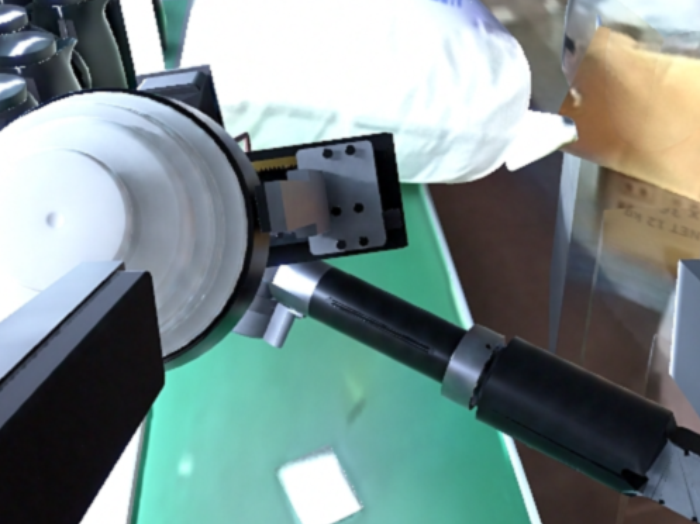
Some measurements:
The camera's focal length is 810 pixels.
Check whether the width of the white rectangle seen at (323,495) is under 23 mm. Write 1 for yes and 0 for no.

0

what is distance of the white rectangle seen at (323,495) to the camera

0.686 m

